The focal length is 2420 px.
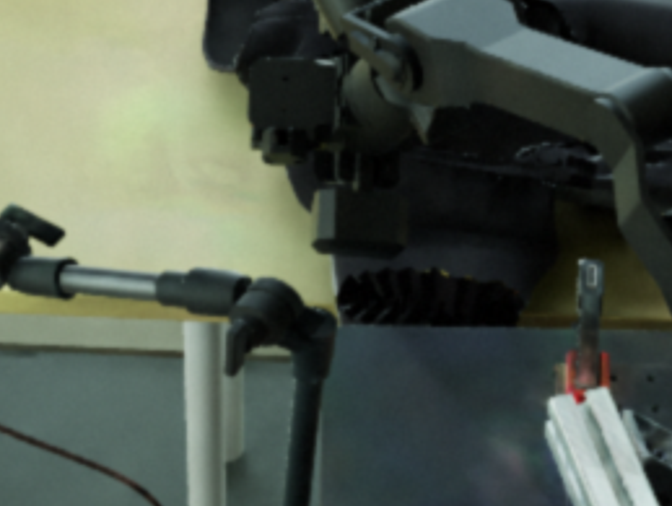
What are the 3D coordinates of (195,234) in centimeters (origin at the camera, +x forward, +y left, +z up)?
(175.1, 10.1, 1.3)

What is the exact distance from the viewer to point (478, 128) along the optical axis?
1811mm

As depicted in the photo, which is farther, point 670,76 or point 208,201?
point 208,201

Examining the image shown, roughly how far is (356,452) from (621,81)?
1.209ft

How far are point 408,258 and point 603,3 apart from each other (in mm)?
277

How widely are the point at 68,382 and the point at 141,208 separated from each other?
812 millimetres

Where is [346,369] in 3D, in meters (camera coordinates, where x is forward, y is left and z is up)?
(1.614, -0.007, -0.078)

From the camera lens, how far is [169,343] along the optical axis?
101.28 inches

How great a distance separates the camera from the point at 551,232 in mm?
1721

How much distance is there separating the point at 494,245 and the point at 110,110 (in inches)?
12.96

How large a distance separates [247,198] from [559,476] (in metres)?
0.354

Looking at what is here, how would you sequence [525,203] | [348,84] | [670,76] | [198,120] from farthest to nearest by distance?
[198,120] → [525,203] → [348,84] → [670,76]

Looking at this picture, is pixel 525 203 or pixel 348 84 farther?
pixel 525 203

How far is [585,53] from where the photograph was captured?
1.355 m

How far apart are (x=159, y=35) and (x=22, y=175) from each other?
18.0 centimetres

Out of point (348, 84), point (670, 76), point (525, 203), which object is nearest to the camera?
point (670, 76)

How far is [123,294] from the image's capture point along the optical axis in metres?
1.397

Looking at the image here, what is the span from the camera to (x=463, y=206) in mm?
1701

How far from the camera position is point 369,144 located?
157.4 cm

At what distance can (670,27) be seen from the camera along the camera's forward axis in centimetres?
178.5

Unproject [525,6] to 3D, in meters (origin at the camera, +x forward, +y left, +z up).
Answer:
(1.781, -0.139, 0.182)

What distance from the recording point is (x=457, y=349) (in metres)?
1.629
